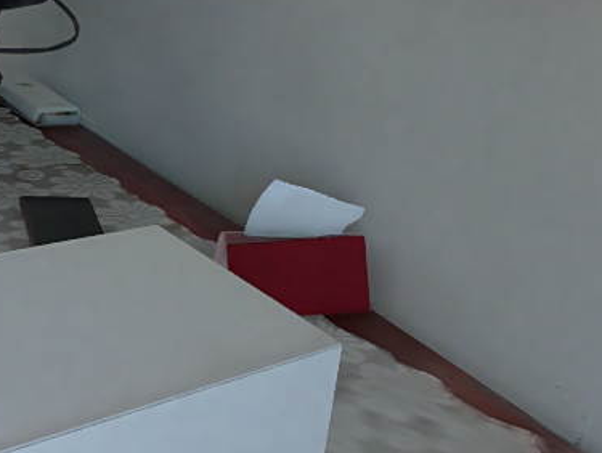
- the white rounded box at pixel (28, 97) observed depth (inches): 54.8
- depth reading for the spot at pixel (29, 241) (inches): 39.6
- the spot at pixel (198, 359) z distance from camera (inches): 23.4
